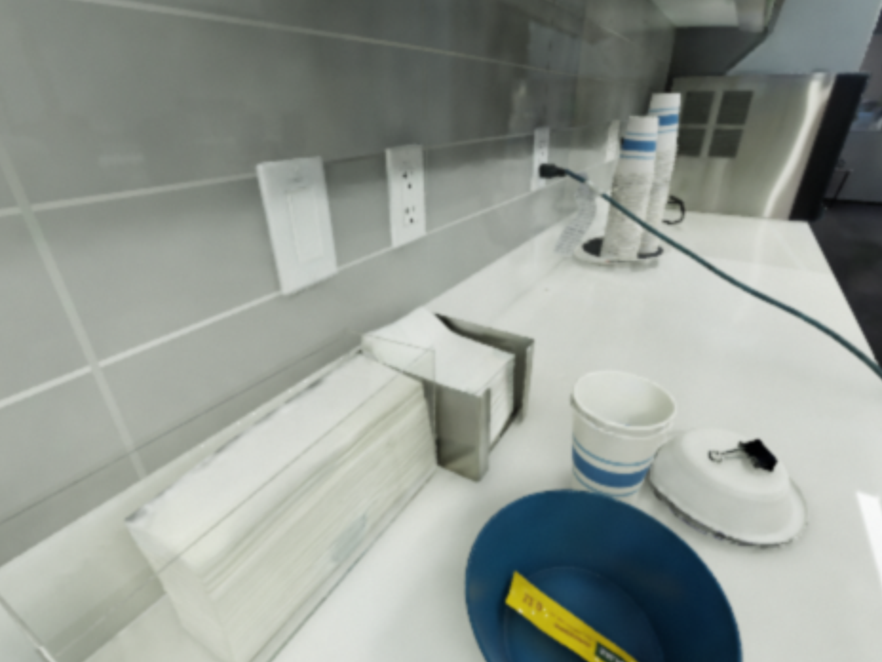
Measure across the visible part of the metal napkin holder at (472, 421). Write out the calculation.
Real span ≈ 5.8 cm
Edges: (435, 432), (489, 432)
Apparent span = 489 - 435 = 54 px
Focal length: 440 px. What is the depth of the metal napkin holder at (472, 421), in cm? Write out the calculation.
Depth = focal length · real span / apparent span = 440 · 5.8 / 54 = 47.3 cm
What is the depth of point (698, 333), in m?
0.78
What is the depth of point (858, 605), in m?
0.35
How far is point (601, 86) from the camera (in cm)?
111.3
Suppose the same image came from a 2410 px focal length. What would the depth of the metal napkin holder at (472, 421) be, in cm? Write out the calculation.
Depth = focal length · real span / apparent span = 2410 · 5.8 / 54 = 258.9 cm
